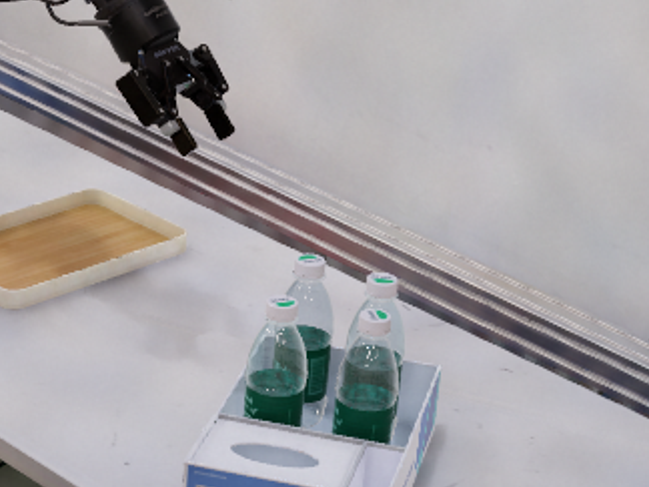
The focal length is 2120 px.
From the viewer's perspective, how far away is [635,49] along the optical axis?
8.260ft

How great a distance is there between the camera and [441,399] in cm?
236.6

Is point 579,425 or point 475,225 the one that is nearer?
point 579,425

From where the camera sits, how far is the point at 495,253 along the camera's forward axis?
2754 mm

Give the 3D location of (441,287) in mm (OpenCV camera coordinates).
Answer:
(151, 57, 2730)

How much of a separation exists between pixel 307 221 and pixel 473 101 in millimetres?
307

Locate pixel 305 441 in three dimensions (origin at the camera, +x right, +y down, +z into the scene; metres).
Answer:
(-0.019, 0.196, 2.097)

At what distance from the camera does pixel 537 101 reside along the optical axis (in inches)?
104.06

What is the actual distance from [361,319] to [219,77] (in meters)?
0.36

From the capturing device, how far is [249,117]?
3.03 meters

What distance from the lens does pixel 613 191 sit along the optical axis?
259.2 centimetres

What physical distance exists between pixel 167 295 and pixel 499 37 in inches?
20.95

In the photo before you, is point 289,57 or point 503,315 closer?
point 503,315

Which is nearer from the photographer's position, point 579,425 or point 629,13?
point 579,425

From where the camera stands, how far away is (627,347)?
2565 millimetres

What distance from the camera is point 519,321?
2.65 m

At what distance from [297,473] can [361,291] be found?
59.7 cm

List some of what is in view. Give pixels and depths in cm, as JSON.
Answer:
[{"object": "water bottle", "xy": [375, 365], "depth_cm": 210.1}, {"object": "wooden tray", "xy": [9, 261], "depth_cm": 259.0}]
